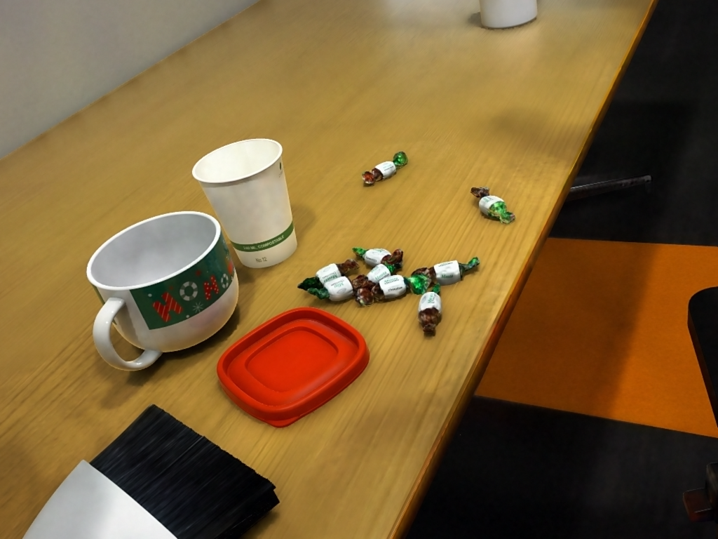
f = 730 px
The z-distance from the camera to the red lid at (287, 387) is 57.2 centimeters.
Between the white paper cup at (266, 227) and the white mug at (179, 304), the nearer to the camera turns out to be the white mug.
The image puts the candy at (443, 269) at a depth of 64.4 centimeters.
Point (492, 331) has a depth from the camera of 58.5 centimeters.
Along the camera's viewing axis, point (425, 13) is 134.7 centimeters out.
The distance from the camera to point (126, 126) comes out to 118.1 centimeters.
